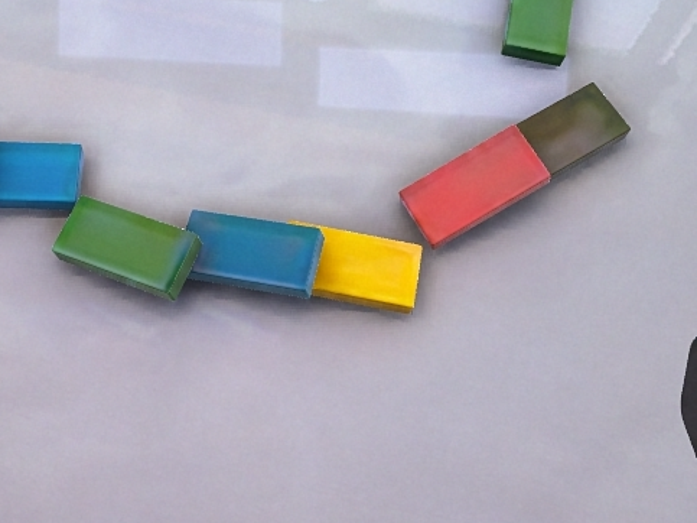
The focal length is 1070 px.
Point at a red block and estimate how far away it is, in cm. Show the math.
Position in the image: (450, 194)
Endpoints: (414, 222), (533, 151)
Size in pixels = √((533 - 414)² + (222 - 151)²) = 139 px
True size ≈ 4.4 cm
Distance = focal length · true size / size in pixels = 1070 · 4.4 / 139 = 33.9 cm
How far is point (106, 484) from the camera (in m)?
0.322
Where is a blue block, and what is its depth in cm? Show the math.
Position in the image: (246, 260)
Endpoints: (246, 287), (258, 218)
Size in pixels = √((258 - 246)² + (287 - 218)²) = 70 px
True size ≈ 2.2 cm
Distance = focal length · true size / size in pixels = 1070 · 2.2 / 70 = 33.6 cm
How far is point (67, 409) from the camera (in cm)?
33.1
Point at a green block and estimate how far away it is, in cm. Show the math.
Position in the image: (108, 254)
Endpoints: (114, 279), (139, 213)
Size in pixels = √((139 - 114)² + (279 - 213)²) = 71 px
True size ≈ 2.2 cm
Distance = focal length · true size / size in pixels = 1070 · 2.2 / 71 = 33.2 cm
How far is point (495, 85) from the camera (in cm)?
37.6
